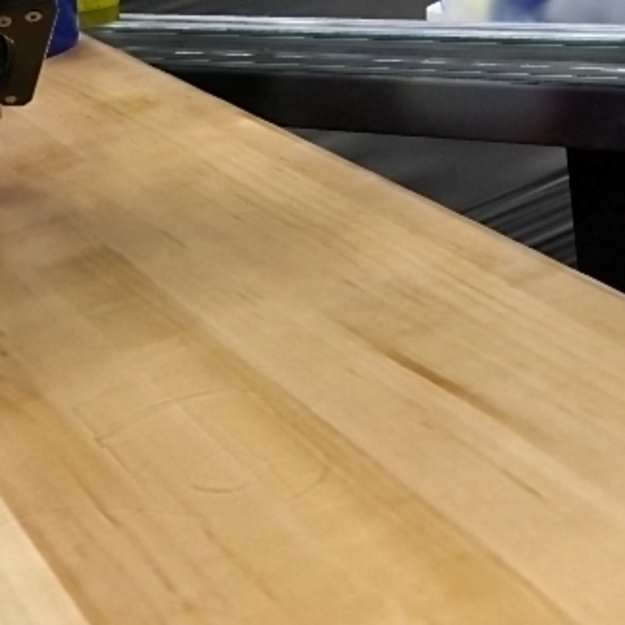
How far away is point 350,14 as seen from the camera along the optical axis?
990 mm

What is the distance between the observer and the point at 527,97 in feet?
2.649

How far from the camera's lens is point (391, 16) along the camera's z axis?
971mm

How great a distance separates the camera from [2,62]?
577mm
